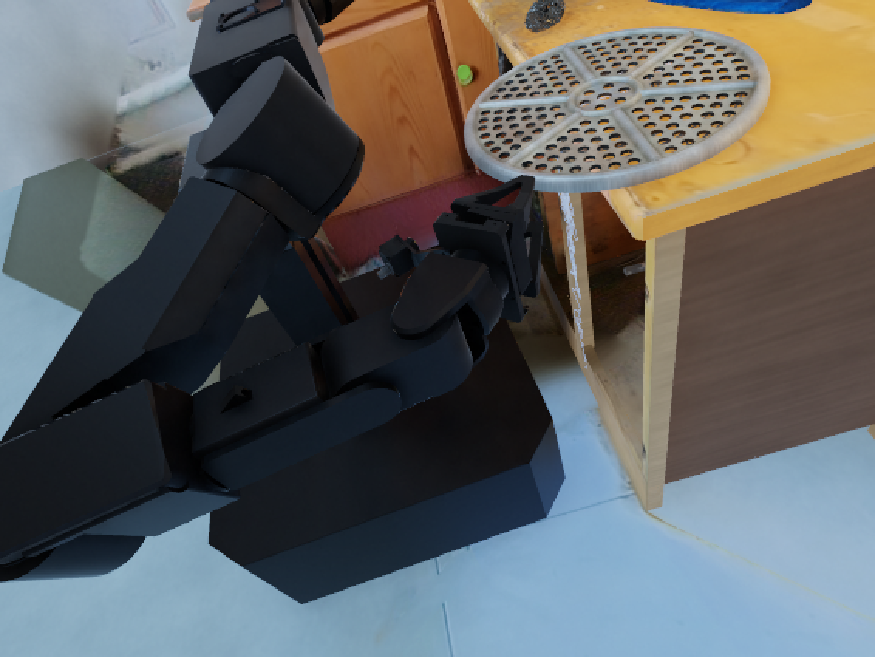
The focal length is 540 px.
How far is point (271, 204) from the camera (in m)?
0.476
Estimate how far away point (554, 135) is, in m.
0.555
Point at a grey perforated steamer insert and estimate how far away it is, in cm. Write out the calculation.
Position in the image: (633, 132)
Endpoints: (463, 140), (769, 79)
Apparent size = √((769 - 463)² + (140 - 79)²) = 312 px
Physical size ≈ 29.8 cm
Depth = focal length · physical size / apparent size = 540 · 29.8 / 312 = 51.6 cm
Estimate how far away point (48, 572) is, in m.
0.388
